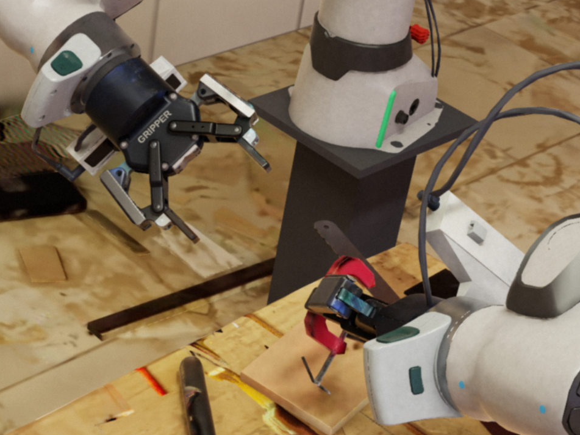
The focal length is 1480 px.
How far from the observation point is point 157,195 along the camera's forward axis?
133.1cm

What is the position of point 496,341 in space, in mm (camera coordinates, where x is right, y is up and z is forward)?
(147, -88, 1052)

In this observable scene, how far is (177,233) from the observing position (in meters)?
2.598

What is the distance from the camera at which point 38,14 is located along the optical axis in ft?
4.429

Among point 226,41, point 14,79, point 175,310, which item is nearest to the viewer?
point 175,310

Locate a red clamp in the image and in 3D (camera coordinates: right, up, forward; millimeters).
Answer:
[311,319], at (19, -89, 1287)

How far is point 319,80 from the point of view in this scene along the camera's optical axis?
5.800ft

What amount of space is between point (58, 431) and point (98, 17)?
379 millimetres

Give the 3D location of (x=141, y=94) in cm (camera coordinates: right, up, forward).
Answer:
(-13.4, 11.1, 132.8)

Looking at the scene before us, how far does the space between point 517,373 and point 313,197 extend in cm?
89.5

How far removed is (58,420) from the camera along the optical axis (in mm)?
1298

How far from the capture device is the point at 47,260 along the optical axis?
246.0 cm

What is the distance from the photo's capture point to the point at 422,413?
110.5 cm

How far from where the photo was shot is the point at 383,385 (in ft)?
3.585

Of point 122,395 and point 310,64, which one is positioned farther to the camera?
point 310,64

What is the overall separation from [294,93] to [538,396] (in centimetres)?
88.9

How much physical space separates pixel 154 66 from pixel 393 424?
1.619 feet

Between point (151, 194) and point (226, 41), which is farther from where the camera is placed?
point (226, 41)
